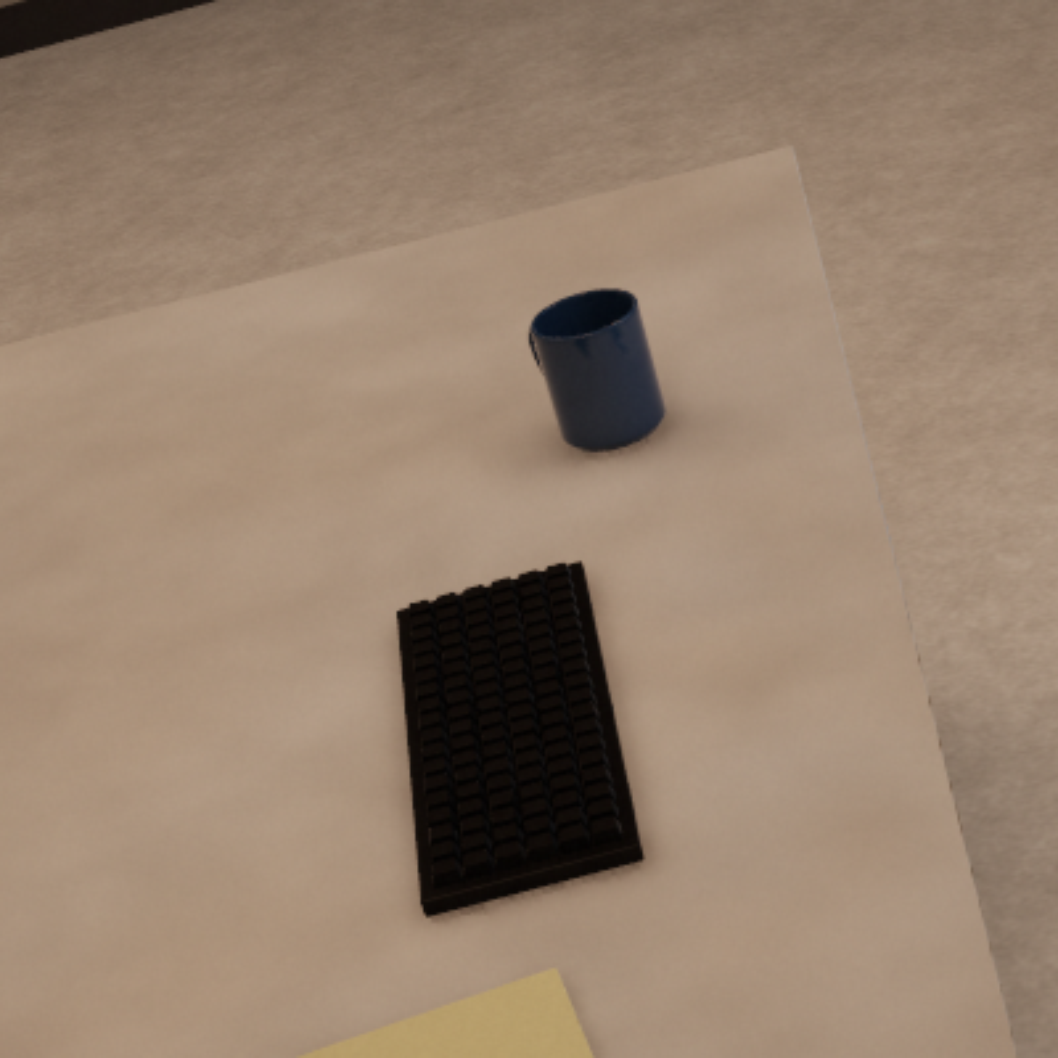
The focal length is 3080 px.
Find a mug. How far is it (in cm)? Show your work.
Position in the image: (588, 408)
Edges: (576, 294), (617, 449)
Size in the image = sqrt((617 - 576)^2 + (449 - 294)^2) = 160 px
Real size ≈ 12.2 cm
Depth = focal length * real size / size in the image = 3080 * 12.2 / 160 = 234.8 cm
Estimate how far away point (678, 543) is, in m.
2.079
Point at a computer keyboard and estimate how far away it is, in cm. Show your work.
Position in the image: (485, 757)
Edges: (410, 757), (616, 715)
Size in the image = sqrt((616 - 410)^2 + (757 - 715)^2) = 210 px
Real size ≈ 13.1 cm
Depth = focal length * real size / size in the image = 3080 * 13.1 / 210 = 192.1 cm
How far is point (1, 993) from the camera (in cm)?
181.7
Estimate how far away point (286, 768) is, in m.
1.958
